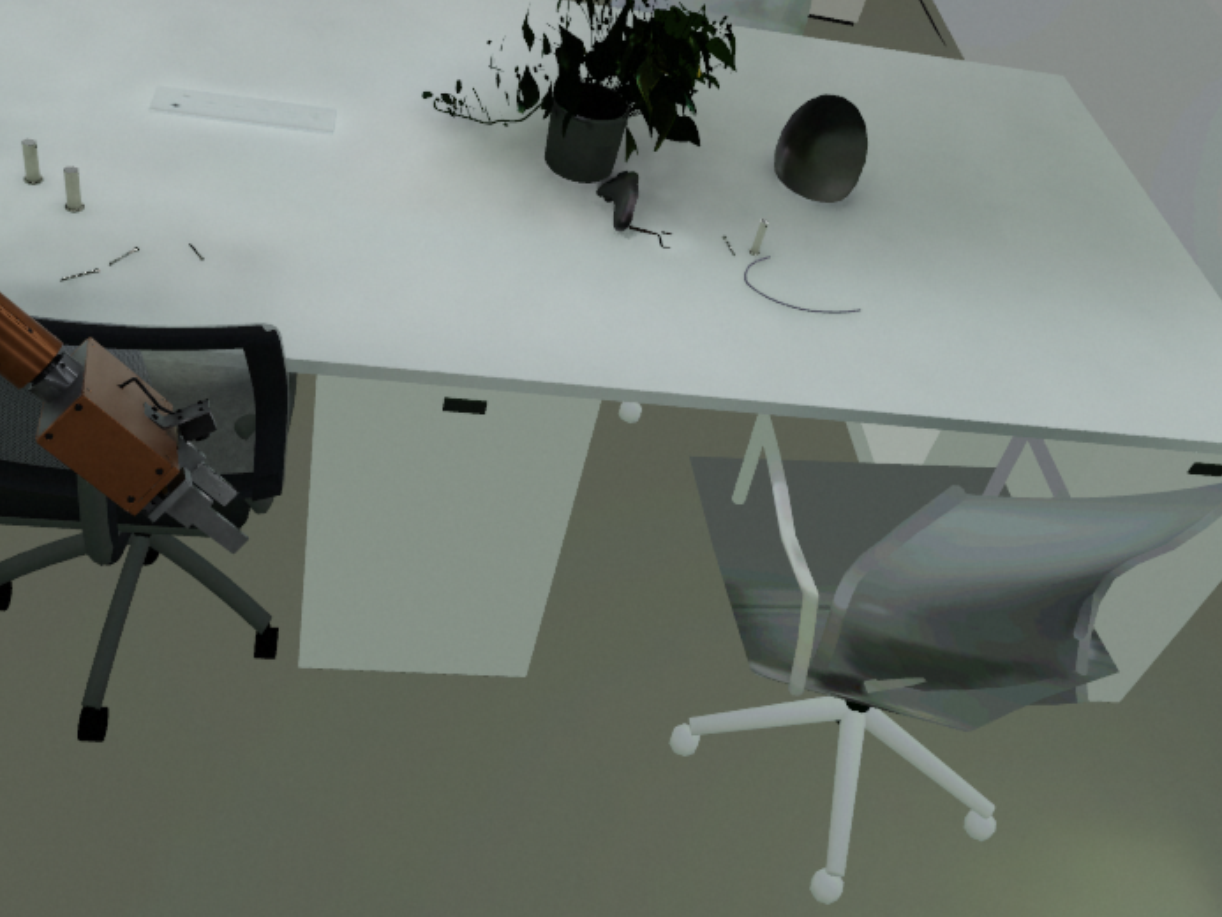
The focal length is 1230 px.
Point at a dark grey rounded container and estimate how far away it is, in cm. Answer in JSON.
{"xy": [829, 150], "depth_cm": 212.8}
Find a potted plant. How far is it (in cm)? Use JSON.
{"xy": [572, 106], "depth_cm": 192.0}
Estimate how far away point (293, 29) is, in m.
2.27
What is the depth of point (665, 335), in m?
1.82
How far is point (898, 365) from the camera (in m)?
1.88
